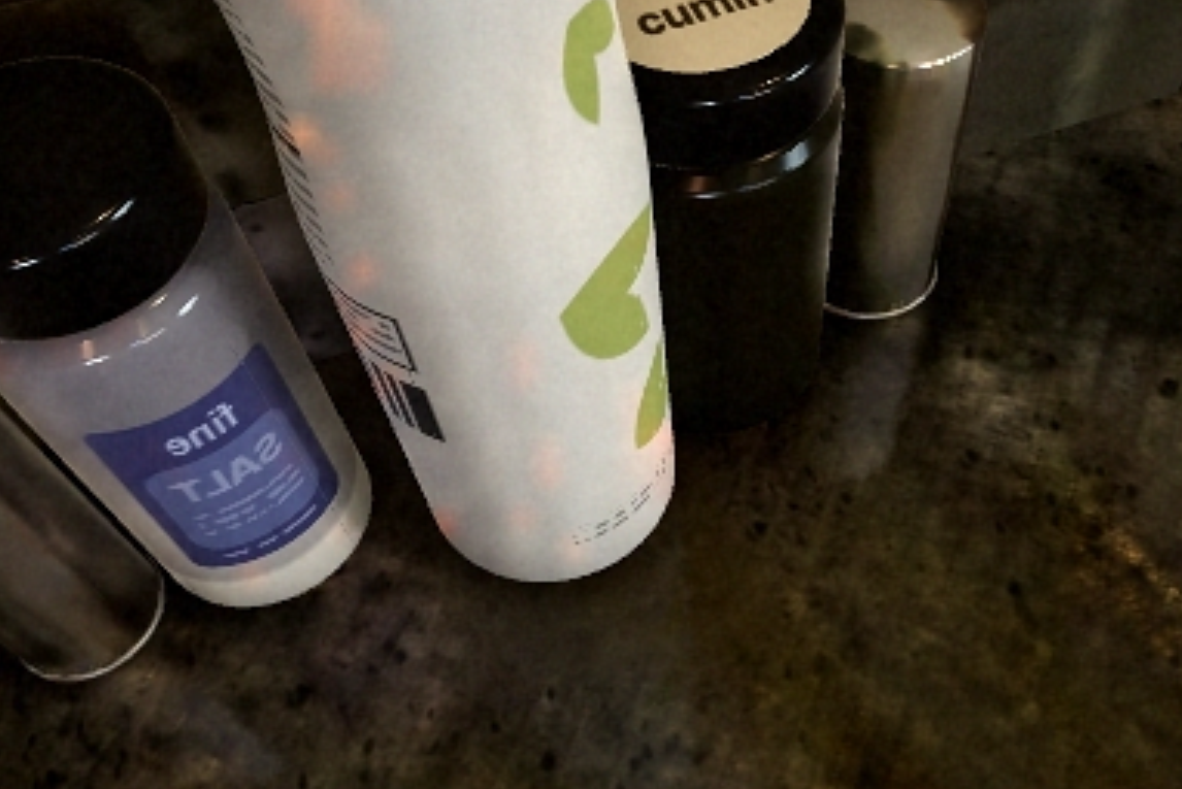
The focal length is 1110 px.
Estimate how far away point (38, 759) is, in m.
0.210
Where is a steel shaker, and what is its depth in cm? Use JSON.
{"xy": [60, 577], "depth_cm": 19.5}
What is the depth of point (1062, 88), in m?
0.272
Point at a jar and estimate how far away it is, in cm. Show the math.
Pixel: (193, 481)
Edge pixels: (83, 479), (307, 356)
Size in the image = sqrt((307 - 83)^2 + (479 - 356)^2) = 256 px
Physical size ≈ 4.2 cm
Depth = focal length * physical size / size in the image = 1110 * 4.2 / 256 = 18.2 cm
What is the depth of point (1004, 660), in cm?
21.0
